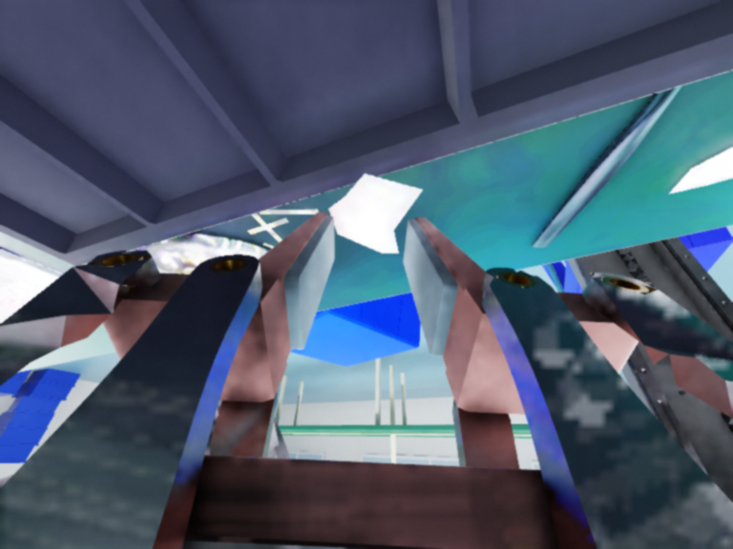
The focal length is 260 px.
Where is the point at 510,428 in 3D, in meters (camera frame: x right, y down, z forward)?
(0.027, 0.029, 0.049)

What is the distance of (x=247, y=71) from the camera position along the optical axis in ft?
0.363

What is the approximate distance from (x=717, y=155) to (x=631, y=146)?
0.181 ft

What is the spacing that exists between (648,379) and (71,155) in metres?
0.609

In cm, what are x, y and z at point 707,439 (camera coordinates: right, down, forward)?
(42.9, 20.8, 33.1)

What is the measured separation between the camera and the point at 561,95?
0.100 meters

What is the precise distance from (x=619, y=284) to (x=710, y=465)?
0.517 meters

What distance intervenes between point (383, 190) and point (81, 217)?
0.227 m

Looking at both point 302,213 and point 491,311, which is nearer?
point 491,311

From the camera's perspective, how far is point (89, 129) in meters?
0.133

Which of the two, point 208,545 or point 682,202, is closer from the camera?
point 208,545

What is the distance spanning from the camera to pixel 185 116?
127mm

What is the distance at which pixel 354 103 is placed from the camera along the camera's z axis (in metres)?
0.120

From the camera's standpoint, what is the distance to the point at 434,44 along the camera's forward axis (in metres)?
0.102

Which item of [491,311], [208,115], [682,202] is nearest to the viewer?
[491,311]

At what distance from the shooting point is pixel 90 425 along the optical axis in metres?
0.018

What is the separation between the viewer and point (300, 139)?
13.5 centimetres
